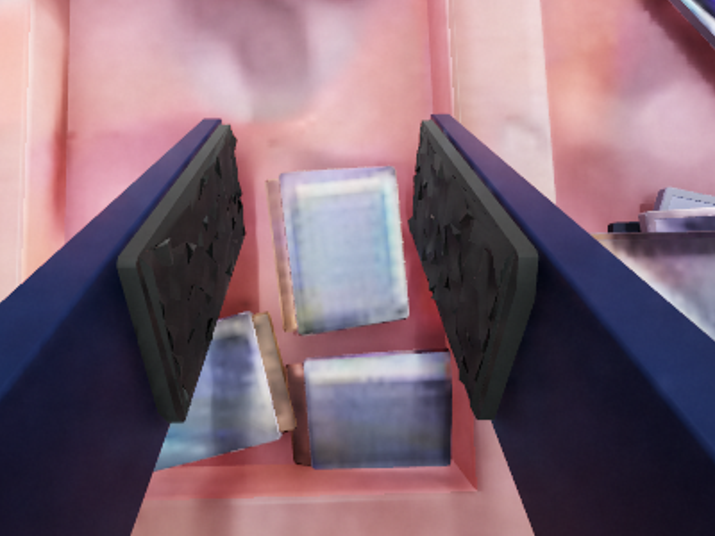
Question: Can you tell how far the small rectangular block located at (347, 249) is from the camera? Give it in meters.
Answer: The small rectangular block located at (347, 249) appears at a camera distance of 0.100 m.

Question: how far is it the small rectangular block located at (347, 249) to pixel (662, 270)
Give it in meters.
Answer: The direct distance between the small rectangular block located at (347, 249) and pixel (662, 270) works out to 0.064 m.

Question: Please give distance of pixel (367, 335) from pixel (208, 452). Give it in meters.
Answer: The segment joining pixel (367, 335) and pixel (208, 452) has a length of 0.044 m.

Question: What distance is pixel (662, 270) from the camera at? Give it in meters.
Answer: The range from the camera to pixel (662, 270) is 0.092 m.

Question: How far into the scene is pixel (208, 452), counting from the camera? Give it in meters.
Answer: Pixel (208, 452) has a depth from the camera of 0.096 m.

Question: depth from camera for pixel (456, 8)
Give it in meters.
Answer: As far as I can tell, pixel (456, 8) is 0.094 m from the camera.

